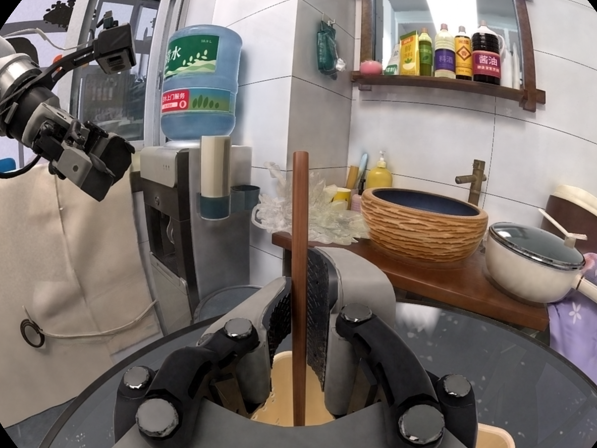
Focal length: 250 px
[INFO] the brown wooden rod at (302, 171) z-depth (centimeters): 10.8
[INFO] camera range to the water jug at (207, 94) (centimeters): 65.9
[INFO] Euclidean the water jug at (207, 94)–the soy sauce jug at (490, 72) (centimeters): 91.4
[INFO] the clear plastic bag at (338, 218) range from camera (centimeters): 67.8
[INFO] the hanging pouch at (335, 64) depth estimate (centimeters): 74.5
